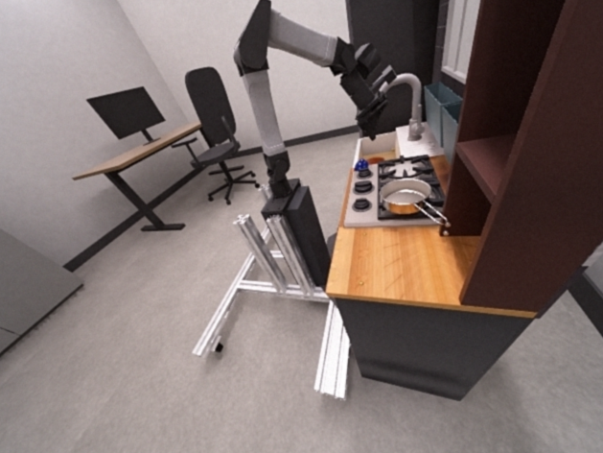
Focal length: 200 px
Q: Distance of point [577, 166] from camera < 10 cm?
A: no
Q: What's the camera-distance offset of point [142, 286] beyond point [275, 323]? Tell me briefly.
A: 52.9 cm behind.
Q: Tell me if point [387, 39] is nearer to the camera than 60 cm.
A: no
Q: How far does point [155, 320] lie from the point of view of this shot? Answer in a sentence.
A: The camera is 122.2 cm from point [155, 320].
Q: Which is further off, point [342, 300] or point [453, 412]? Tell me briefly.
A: Farther: point [453, 412]
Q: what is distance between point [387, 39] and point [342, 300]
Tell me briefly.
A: About 92.3 cm, straight-line.
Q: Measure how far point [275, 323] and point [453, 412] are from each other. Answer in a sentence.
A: The distance is about 70.0 cm.
